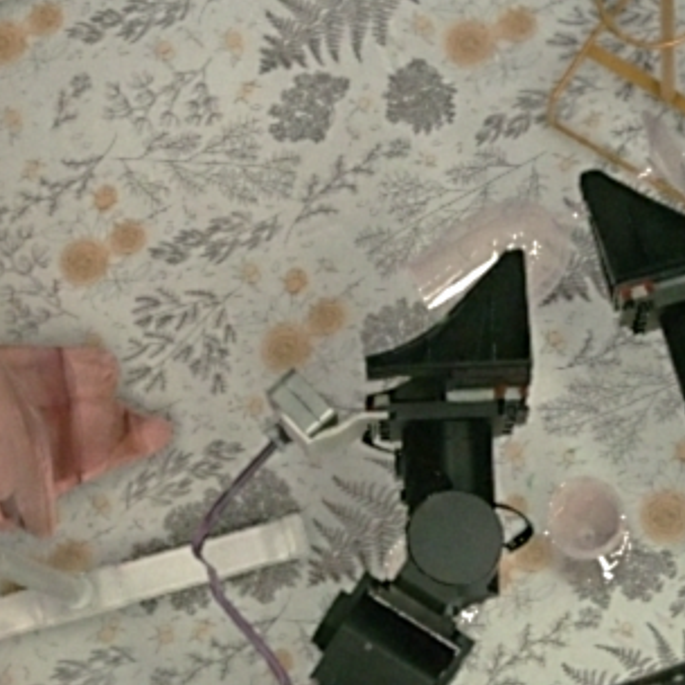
* **the point at (x=136, y=197) depth estimate:** 6 ft
* **the point at (x=93, y=89) depth estimate:** 7 ft
* **range to the translucent pink wine glass at (x=571, y=532):** 6 ft
* **viewer distance to the point at (x=668, y=555):** 6 ft
* **the point at (x=93, y=89)–the translucent pink wine glass at (x=571, y=532) distance:** 2 ft
* **depth to the point at (x=582, y=23):** 6 ft
